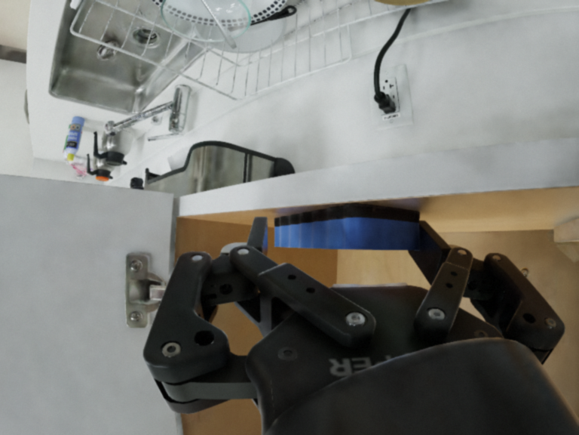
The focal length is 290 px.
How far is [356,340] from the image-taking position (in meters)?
0.069

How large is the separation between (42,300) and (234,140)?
0.626m

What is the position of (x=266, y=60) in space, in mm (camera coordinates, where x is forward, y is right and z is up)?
(658, -59, 405)

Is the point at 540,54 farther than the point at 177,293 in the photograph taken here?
Yes

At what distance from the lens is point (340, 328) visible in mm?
71

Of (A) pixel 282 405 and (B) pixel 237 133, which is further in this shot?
(B) pixel 237 133

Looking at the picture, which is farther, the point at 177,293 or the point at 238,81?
the point at 238,81

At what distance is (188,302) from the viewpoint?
0.274ft

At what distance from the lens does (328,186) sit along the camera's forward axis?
0.142 meters

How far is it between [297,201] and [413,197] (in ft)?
0.210

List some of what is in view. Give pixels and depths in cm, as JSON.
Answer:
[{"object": "spoon", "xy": [228, 40], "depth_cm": 43.0}, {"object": "white dish rack", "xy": [257, 34], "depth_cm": 59.1}, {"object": "steel carafe", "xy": [113, 147], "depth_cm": 112.6}]

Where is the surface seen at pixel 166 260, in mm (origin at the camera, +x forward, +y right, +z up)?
(237, -110, -39)

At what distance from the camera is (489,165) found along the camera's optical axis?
90 mm

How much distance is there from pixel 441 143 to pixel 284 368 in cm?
41.6

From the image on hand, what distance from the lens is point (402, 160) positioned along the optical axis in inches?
4.57

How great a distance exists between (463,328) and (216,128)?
83.2 centimetres

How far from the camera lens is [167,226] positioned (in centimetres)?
24.0

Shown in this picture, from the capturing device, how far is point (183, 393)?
2.57 inches
